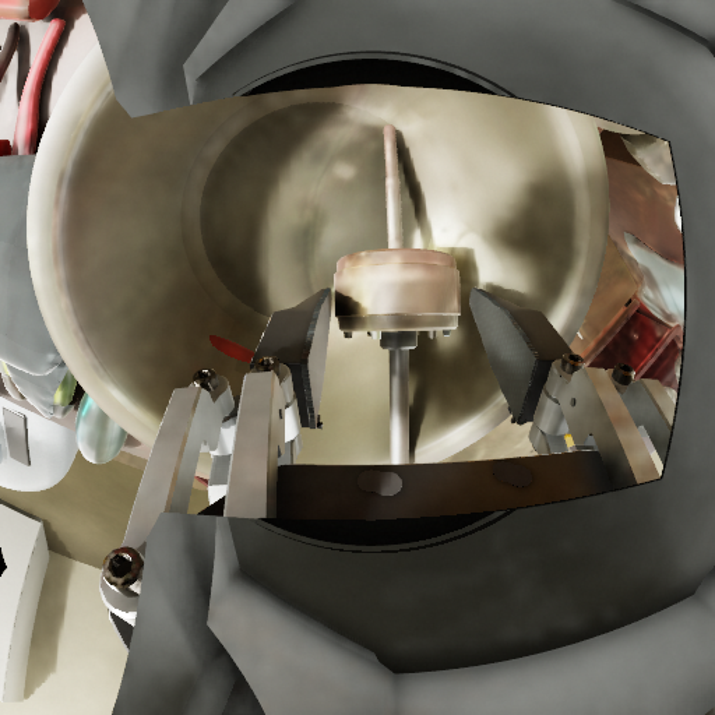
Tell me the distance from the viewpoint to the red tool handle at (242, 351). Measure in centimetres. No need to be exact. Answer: Approx. 16 cm.
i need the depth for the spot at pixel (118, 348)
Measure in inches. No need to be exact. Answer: Approx. 4 in.
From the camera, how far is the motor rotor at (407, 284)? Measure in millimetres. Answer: Approx. 112 mm.
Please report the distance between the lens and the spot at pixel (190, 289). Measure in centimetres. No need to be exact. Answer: Approx. 15 cm.
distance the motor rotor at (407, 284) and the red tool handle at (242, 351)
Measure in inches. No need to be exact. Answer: Approx. 3 in.
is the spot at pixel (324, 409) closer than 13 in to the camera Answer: Yes.
